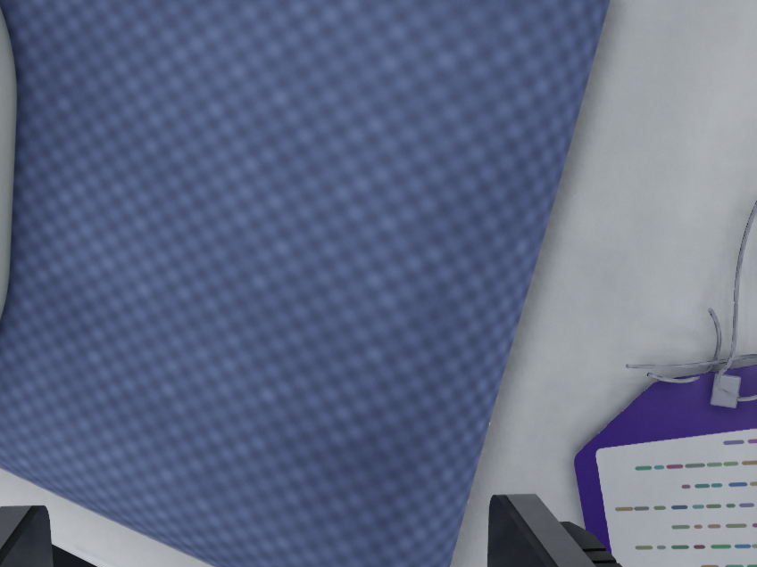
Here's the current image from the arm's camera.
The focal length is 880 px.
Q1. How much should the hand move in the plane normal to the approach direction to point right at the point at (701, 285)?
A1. 10.0 centimeters right, 3.7 centimeters up

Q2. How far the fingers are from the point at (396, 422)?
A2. ~6.8 centimeters

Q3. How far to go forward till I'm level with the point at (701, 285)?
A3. ~5.8 centimeters

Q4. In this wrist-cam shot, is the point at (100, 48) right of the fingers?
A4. no

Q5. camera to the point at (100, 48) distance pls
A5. ~22.4 centimeters

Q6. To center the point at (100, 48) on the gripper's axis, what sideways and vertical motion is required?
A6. 4.3 centimeters left, 9.4 centimeters up

